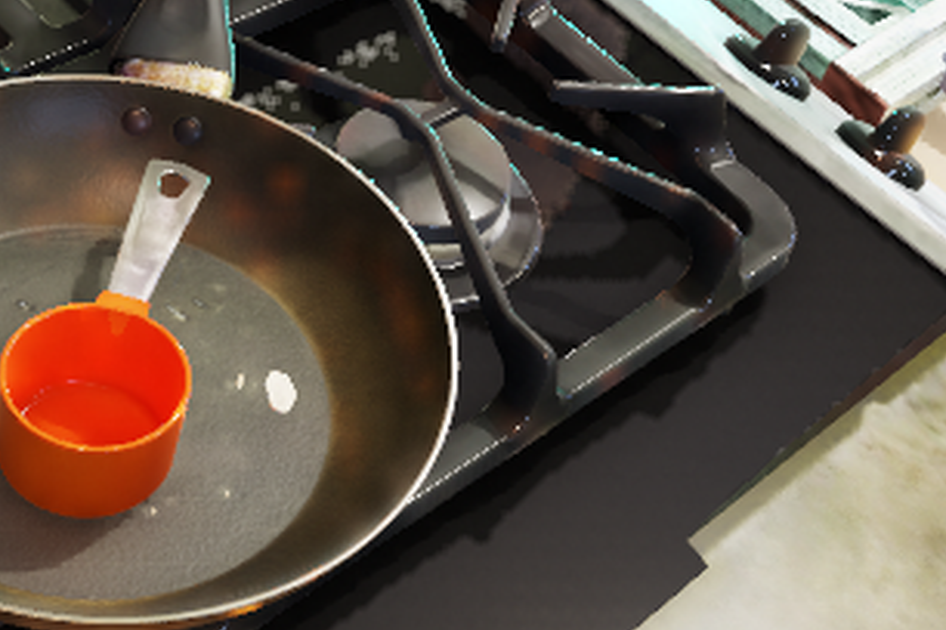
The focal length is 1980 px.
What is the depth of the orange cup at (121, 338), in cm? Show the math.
Real size ≈ 4.5 cm
Edge pixels: (18, 330), (179, 344)
Size in pixels = √((179 - 18)² + (344 - 330)²) = 162 px
Depth = focal length × real size / size in pixels = 1980 × 4.5 / 162 = 55.0 cm
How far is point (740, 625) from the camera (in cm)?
65.5
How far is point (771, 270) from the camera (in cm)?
75.2
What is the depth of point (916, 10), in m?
1.043
